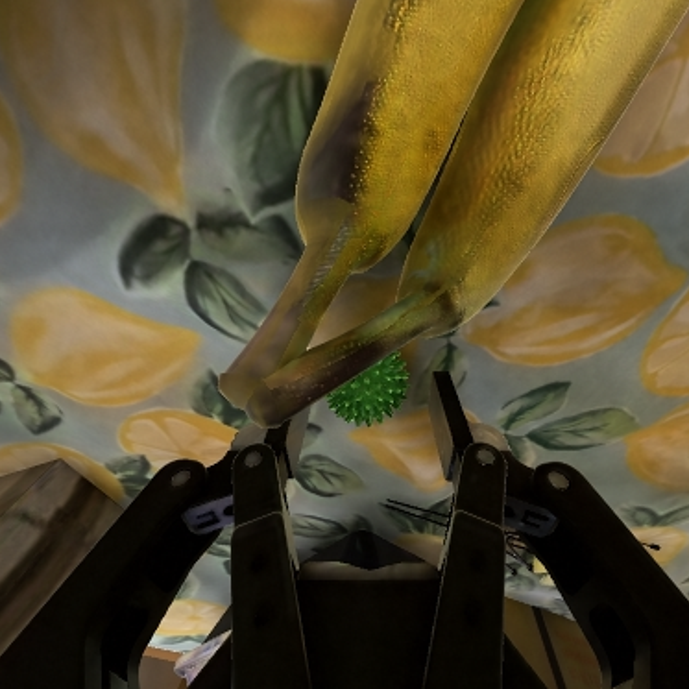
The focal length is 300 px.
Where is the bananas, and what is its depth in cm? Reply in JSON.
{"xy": [449, 47], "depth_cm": 6.9}
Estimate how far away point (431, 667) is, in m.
0.05
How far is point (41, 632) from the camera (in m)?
0.06
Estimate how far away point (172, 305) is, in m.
0.12
